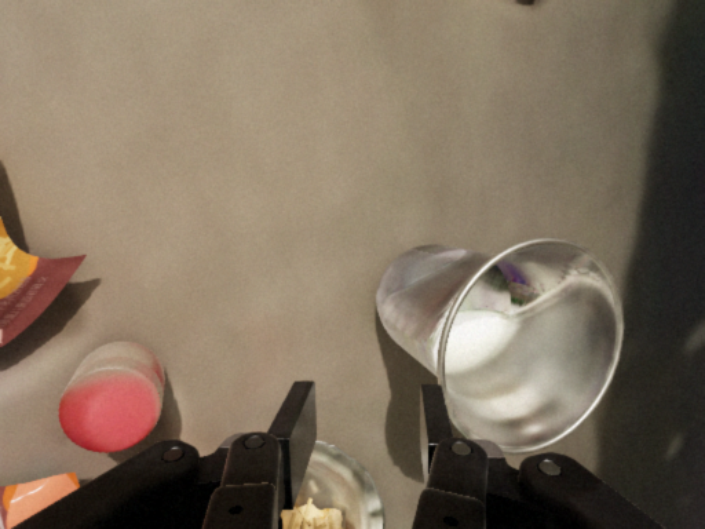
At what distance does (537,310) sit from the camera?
0.996ft

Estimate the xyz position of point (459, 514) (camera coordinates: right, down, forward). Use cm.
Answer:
(1.8, 4.3, 8.0)

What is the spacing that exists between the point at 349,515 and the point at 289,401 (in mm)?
284

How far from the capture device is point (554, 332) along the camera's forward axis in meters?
0.29

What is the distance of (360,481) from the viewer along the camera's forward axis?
35.6 cm

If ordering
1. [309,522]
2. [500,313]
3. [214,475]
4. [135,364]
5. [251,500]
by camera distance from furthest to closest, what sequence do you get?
[309,522], [500,313], [135,364], [214,475], [251,500]

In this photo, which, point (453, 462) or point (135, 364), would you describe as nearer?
point (453, 462)

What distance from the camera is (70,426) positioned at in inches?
10.09

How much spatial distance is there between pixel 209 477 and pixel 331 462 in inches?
10.13

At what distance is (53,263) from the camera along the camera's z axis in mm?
263

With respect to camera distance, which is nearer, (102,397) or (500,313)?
(102,397)

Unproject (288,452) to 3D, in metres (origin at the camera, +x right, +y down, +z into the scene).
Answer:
(-0.017, 0.049, 0.122)

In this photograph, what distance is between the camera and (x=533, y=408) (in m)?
0.28

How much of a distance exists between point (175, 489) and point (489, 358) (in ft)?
0.86

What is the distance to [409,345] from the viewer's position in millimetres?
298

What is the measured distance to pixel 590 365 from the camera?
273 mm
